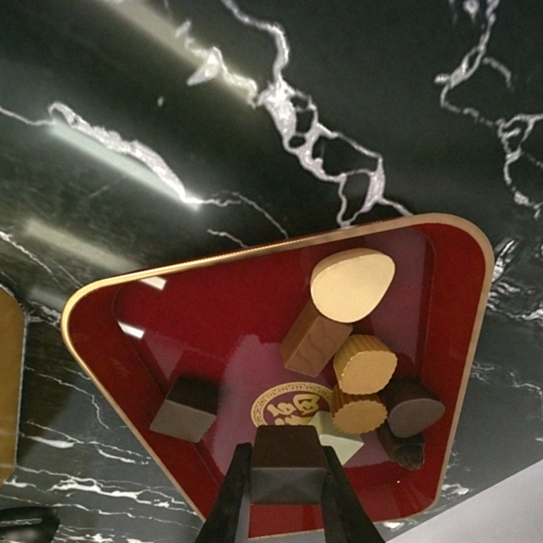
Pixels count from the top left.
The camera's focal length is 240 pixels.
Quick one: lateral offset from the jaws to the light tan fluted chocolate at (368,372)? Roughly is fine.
Right 4 centimetres.

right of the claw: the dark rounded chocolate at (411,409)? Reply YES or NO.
YES.

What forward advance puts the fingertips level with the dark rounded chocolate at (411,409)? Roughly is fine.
~3 centimetres.

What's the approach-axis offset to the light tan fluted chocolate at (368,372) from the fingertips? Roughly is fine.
~2 centimetres.

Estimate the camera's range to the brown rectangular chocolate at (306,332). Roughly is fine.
~11 centimetres.

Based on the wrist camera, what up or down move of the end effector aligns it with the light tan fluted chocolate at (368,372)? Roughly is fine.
Up 3 centimetres.

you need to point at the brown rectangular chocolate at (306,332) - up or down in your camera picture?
Up.

